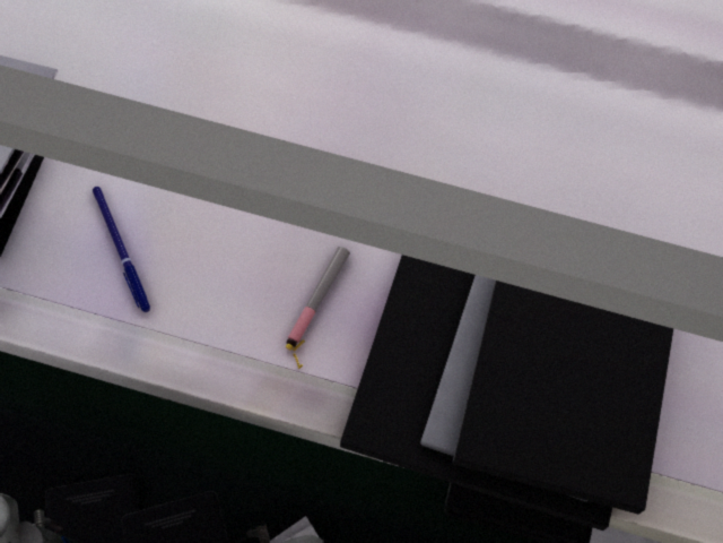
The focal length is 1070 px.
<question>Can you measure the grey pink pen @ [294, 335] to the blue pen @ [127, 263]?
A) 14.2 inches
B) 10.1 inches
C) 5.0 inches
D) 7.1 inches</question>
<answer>D</answer>
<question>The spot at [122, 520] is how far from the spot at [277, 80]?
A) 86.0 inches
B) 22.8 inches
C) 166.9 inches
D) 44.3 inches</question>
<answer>B</answer>
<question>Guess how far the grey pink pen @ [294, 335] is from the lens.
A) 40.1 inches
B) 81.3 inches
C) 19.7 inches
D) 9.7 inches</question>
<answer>A</answer>
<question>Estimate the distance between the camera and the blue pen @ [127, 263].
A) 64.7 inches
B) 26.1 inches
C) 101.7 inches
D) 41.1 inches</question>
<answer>D</answer>
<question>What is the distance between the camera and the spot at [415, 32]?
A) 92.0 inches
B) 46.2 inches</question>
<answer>B</answer>
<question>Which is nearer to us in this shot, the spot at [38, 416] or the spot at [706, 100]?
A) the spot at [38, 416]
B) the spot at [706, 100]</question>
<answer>B</answer>
